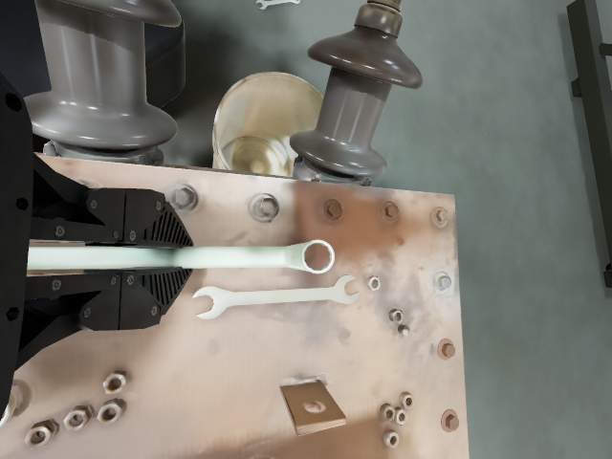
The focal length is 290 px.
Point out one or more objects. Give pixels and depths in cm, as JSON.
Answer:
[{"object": "silver open end wrench", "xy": [220, 302], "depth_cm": 24.9}, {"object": "hex nut", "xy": [117, 374], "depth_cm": 21.5}, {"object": "dark brown insulator", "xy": [374, 33], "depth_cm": 29.2}]

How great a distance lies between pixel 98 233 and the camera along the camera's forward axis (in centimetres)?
10.9

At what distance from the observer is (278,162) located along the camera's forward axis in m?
1.004

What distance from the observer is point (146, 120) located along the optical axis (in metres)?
0.276

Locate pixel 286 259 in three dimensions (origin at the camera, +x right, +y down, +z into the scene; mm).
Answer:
(-12, 19, 185)

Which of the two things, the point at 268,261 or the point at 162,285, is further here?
the point at 268,261

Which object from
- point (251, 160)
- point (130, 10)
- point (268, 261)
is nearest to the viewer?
point (268, 261)

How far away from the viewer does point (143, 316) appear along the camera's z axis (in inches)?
5.54

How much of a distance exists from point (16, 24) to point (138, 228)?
0.668 metres

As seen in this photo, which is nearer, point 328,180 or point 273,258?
point 273,258

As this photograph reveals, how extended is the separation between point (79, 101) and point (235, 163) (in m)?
0.713

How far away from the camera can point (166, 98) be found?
2.540 ft

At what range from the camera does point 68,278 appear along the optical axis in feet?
0.314

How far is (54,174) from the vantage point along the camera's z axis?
3.74 inches

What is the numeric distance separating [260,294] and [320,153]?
6.61 inches

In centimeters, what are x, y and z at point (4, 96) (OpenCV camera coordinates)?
(-6.4, -2.9, 6.2)

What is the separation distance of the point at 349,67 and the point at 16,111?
10.54 inches

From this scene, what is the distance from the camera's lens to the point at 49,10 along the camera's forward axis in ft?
0.698
